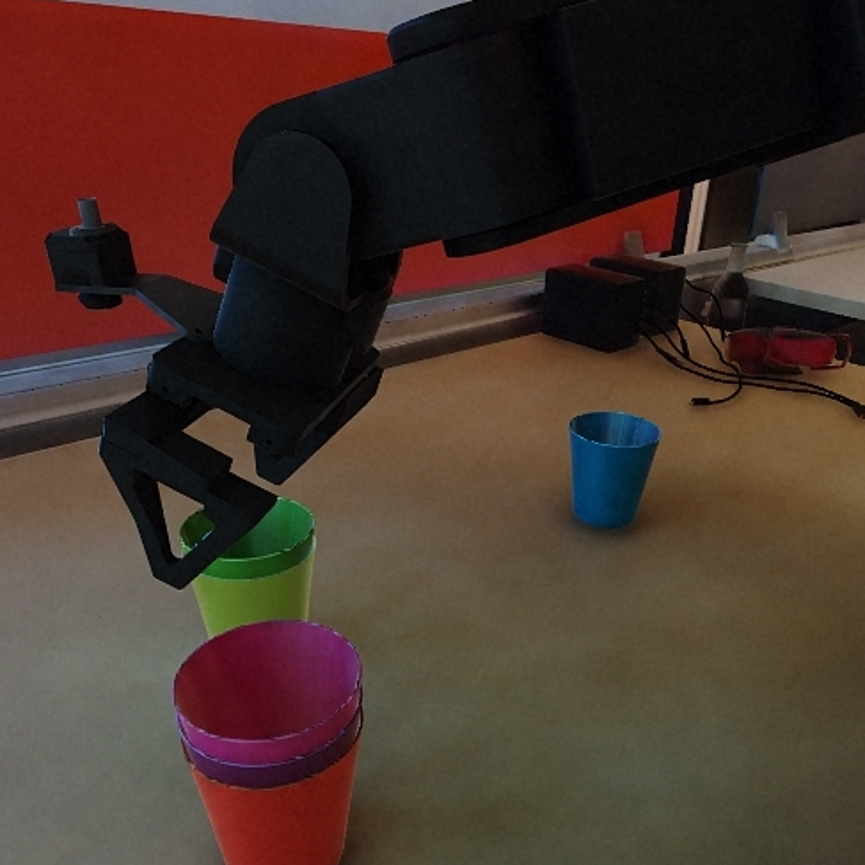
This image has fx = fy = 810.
The pink plastic cup at (242, 691) is how far from the camera? Round it. Spell it out.

Thirty-nine centimetres.

Please determine how far apart the black box at (578, 288) and the pink plastic cup at (242, 691) are. Round it. Spell it out.

Ninety-two centimetres.

Edge to edge, how wide is the blue plastic cup at (627, 457)? Round it. Spell it out.

Seven centimetres.

How far is the blue plastic cup at (627, 457) from me, looking through this camera? Round it. Spell it out.

Sixty-six centimetres.

